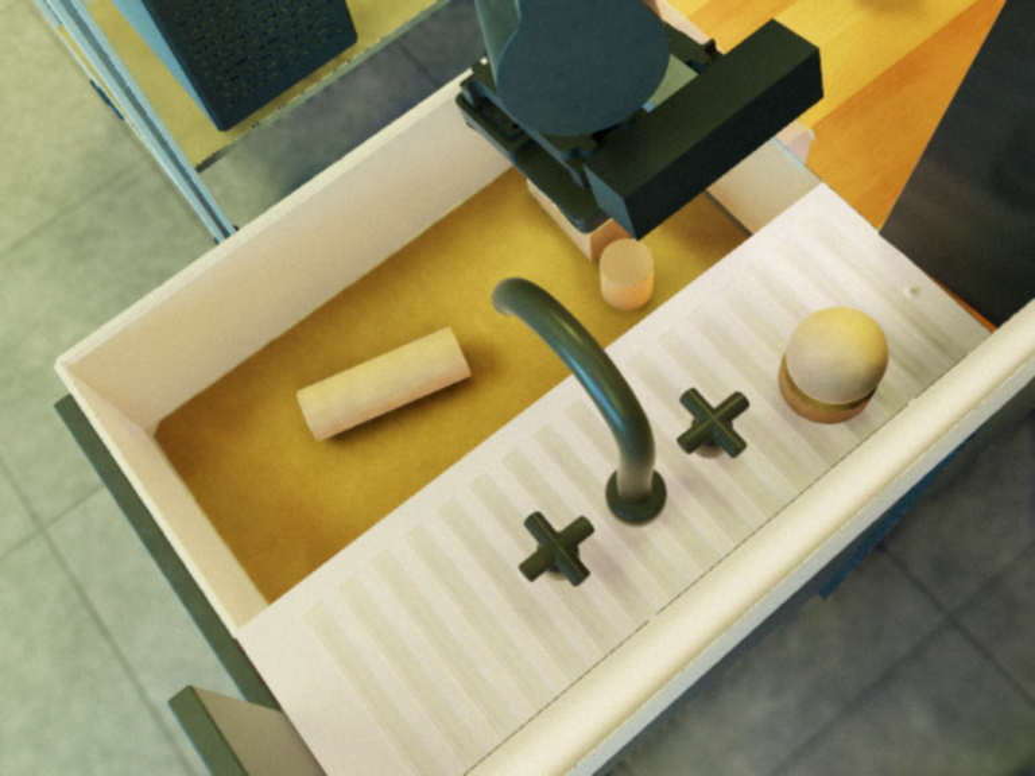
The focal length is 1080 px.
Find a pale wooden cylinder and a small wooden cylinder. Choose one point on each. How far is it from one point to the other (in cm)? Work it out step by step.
Pale wooden cylinder: at (406, 384), depth ≈ 56.7 cm
Small wooden cylinder: at (627, 266), depth ≈ 57.4 cm
Difference across the image ≈ 13.3 cm
Depth difference = 57.4 - 56.7 = 0.7 cm
Straight-line distance = √(difference across the image² + depth difference²) = √(13.3² + 0.7²) = 13.3 cm
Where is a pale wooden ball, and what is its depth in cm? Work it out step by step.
Location: (828, 373)
Opposite edges: (801, 391), (873, 320)
Apparent size = √((873 - 801)² + (391 - 320)²) = 101 px
Real size ≈ 4.0 cm
Depth = focal length · real size / apparent size = 1080 · 4.0 / 101 = 42.8 cm
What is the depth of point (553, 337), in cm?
37.4
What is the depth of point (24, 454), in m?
1.095
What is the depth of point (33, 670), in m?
1.012
